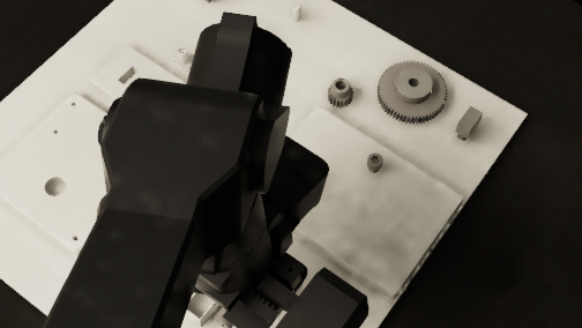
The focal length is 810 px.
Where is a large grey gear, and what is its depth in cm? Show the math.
Pixel: (407, 80)
Endpoints: (377, 84), (446, 100)
Apparent span = sqrt((446 - 377)**2 + (100 - 84)**2) = 71 px
Physical span ~ 6.3 cm
Distance = focal length * physical span / apparent span = 810 * 6.3 / 71 = 71.9 cm
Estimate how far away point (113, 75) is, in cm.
72.1
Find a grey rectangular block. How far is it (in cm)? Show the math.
Pixel: (468, 124)
Endpoints: (457, 137), (478, 110)
Apparent span = sqrt((478 - 457)**2 + (137 - 110)**2) = 34 px
Physical span ~ 3.1 cm
Distance = focal length * physical span / apparent span = 810 * 3.1 / 34 = 73.9 cm
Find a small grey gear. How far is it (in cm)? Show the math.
Pixel: (342, 95)
Endpoints: (340, 78), (340, 108)
Apparent span = 108 - 78 = 30 px
Physical span ~ 2.6 cm
Distance = focal length * physical span / apparent span = 810 * 2.6 / 30 = 70.2 cm
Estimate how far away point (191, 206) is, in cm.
32.4
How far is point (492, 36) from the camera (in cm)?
77.6
